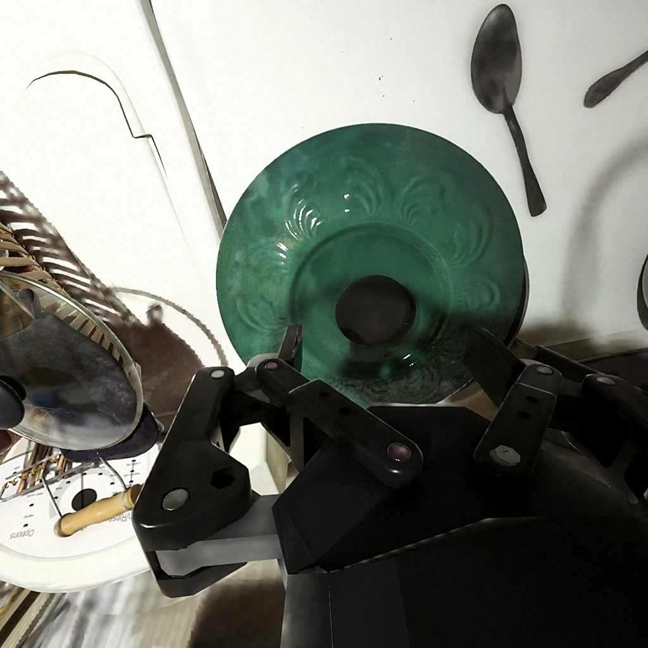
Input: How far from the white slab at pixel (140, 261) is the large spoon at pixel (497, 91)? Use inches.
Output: 14.9 inches
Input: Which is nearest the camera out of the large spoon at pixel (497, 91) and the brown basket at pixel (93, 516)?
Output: the large spoon
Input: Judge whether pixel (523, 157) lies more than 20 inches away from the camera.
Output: nope
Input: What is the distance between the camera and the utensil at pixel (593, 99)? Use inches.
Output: 10.8 inches
